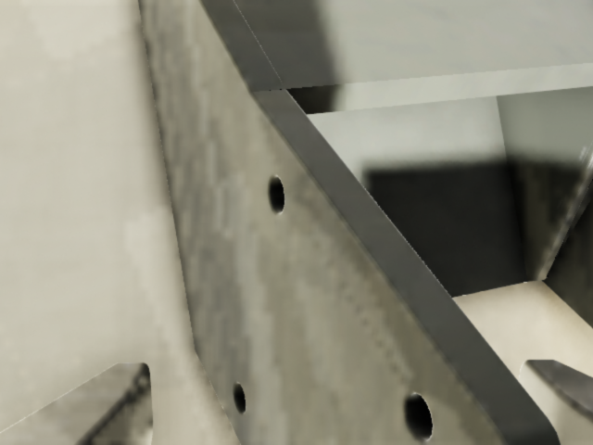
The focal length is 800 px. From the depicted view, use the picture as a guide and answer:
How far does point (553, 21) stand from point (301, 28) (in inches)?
1.94

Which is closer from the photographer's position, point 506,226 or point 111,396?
point 111,396

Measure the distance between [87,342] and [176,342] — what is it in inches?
0.63

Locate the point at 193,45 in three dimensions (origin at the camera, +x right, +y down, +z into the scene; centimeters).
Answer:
(-1.7, -2.8, 12.8)

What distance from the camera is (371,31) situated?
5.03 inches

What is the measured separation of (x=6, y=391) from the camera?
0.134 metres

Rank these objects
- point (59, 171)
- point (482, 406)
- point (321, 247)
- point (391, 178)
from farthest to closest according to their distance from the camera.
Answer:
point (391, 178), point (59, 171), point (321, 247), point (482, 406)

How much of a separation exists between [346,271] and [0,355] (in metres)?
0.072

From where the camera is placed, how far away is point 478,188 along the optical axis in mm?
175

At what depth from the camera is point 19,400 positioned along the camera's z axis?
135 mm

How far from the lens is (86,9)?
0.484ft

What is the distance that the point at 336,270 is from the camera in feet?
0.309

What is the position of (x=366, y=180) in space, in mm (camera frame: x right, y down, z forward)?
(14, -9, 164)

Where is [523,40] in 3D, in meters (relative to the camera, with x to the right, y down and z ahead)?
(0.039, -0.031, 0.136)

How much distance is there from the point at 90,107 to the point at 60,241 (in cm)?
2.5

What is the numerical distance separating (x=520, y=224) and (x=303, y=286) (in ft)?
0.295

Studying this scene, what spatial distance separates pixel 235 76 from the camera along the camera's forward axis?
0.375 ft

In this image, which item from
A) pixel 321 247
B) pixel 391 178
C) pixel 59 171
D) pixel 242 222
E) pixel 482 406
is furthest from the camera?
pixel 391 178

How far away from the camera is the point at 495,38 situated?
13.5 centimetres

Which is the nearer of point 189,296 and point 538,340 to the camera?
point 189,296

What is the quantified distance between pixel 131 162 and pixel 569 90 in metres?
0.087

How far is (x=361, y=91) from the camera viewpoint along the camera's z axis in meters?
0.119

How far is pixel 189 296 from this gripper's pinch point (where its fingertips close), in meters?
0.048

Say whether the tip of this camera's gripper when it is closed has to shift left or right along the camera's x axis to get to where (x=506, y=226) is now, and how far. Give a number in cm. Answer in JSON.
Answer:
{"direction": "right", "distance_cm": 4.1}

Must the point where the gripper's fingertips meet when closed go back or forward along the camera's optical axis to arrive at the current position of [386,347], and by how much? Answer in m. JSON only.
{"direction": "back", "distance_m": 0.021}

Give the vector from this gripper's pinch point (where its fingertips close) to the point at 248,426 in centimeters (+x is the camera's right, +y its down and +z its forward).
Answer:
(-1.3, 0.9, 2.0)

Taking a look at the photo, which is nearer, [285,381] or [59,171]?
[285,381]
